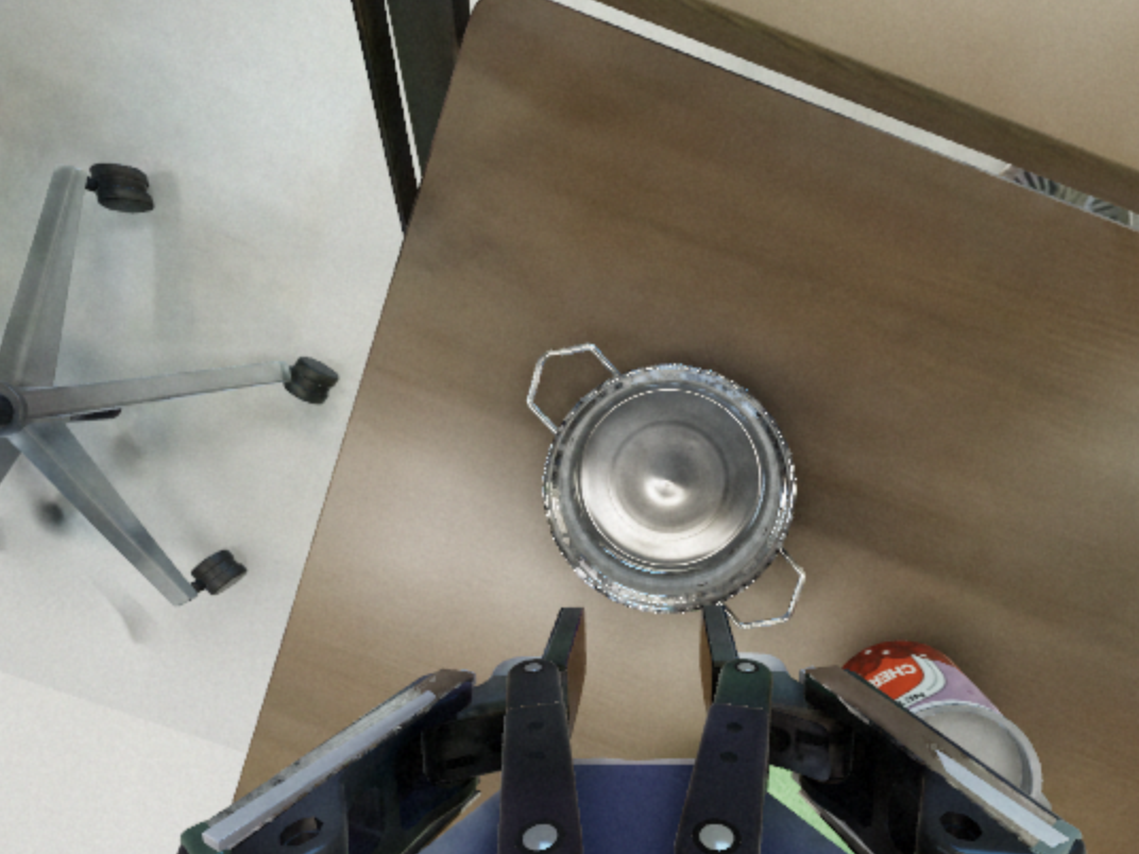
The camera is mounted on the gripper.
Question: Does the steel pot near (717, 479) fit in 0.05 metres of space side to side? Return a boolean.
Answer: False

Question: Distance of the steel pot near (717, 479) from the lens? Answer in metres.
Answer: Around 0.265 metres

